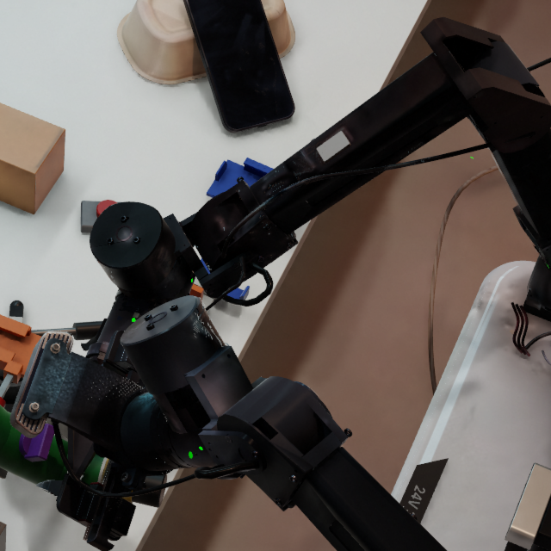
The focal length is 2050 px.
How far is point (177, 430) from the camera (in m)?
1.389
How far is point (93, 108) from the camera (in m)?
2.118
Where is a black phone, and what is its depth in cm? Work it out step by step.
Position in the image: (241, 79)
Endpoints: (205, 69), (276, 47)
Apparent size = sqrt((276 - 205)^2 + (69 - 47)^2) = 74 px
Physical size ≈ 8.1 cm
Distance = focal length * physical size / apparent size = 2050 * 8.1 / 74 = 224.4 cm
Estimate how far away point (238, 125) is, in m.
2.102
